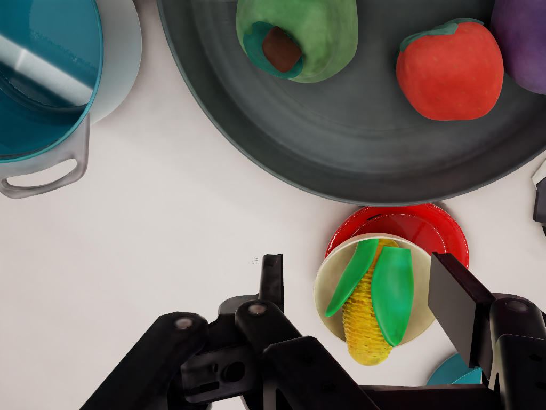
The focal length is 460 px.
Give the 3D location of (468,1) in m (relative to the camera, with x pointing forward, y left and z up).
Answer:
(0.258, -0.109, 0.113)

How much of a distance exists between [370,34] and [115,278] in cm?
23.1

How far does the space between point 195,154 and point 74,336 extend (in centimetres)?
16.7

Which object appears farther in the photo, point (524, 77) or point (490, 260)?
point (490, 260)

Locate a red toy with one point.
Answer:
(452, 52)

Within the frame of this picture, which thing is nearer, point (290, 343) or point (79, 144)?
point (290, 343)

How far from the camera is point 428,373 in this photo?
1.147 ft

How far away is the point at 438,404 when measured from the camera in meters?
0.091

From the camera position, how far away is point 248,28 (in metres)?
0.199

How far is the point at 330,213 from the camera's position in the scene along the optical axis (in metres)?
0.308

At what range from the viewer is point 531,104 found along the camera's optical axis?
27.3 cm

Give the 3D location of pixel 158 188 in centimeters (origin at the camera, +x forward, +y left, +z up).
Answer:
(30.4, 7.5, 1.1)

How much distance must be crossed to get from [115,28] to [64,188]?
0.431 feet

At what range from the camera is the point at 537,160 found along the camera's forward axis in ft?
0.968

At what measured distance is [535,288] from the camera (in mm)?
325

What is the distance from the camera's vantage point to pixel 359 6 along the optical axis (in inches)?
10.20

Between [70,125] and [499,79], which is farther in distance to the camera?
[70,125]

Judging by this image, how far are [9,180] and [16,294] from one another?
3.36 inches
